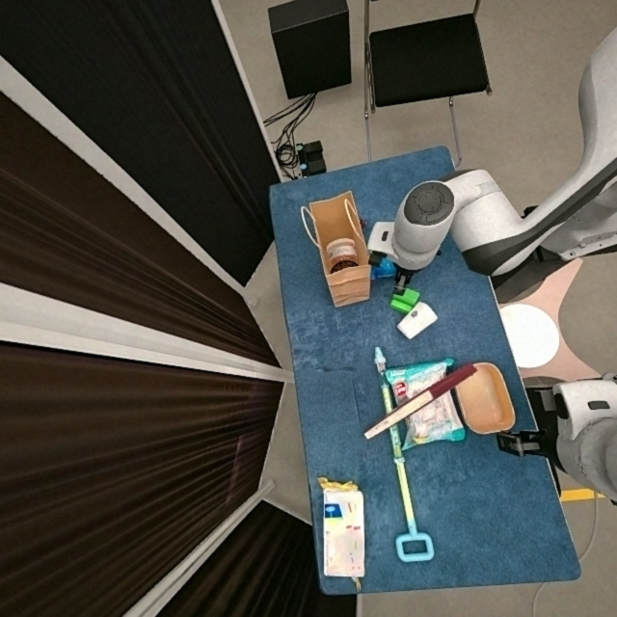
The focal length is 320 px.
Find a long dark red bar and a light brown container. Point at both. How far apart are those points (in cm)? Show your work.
Long dark red bar: at (408, 405), depth ≈ 82.8 cm
Light brown container: at (483, 413), depth ≈ 84.1 cm
Difference across the image ≈ 20.3 cm
Depth difference = 84.1 - 82.8 = 1.3 cm
Total distance = √(difference across the image² + depth difference²) = √(20.3² + 1.3²) = 20.3 cm
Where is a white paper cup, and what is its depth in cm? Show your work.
Pixel: (422, 320)
Opposite edges: (404, 334), (429, 308)
Apparent span = √((429 - 404)² + (334 - 308)²) = 36 px
True span ≈ 9.7 cm
Distance from the camera = focal length × true span / apparent span = 320 × 9.7 / 36 = 86.2 cm
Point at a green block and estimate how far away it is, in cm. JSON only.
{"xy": [399, 301], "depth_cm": 92.3}
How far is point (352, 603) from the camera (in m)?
0.929
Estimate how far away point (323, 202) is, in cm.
79.2
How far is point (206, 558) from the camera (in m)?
0.870
